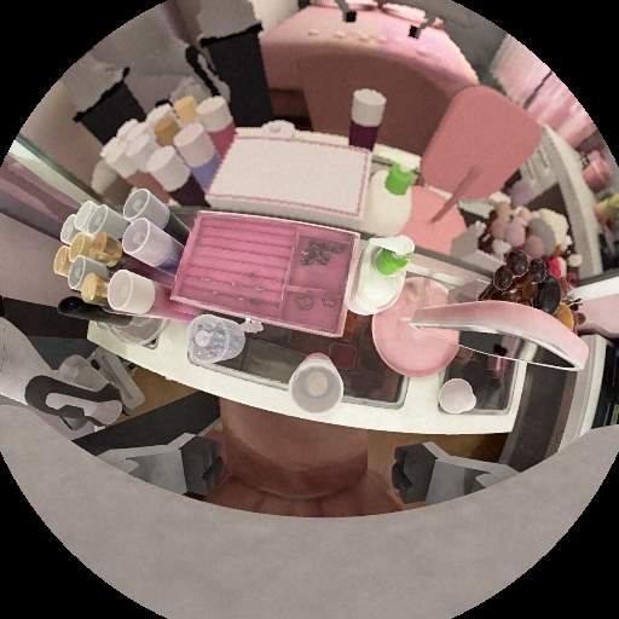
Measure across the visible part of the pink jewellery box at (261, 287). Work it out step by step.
True size ≈ 16.0 cm
Endpoints: (254, 332), (273, 217)
Size in the image = √((273 - 254)² + (332 - 217)²) = 117 px
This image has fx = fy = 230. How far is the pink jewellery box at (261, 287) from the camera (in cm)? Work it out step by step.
Distance from the camera = focal length × true size / size in the image = 230 × 16.0 / 117 = 31.5 cm
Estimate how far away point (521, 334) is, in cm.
9.3
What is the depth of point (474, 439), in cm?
103.3
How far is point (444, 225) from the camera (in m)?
0.231
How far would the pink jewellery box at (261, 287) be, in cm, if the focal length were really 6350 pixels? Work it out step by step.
Distance from the camera = focal length × true size / size in the image = 6350 × 16.0 / 117 = 868.4 cm
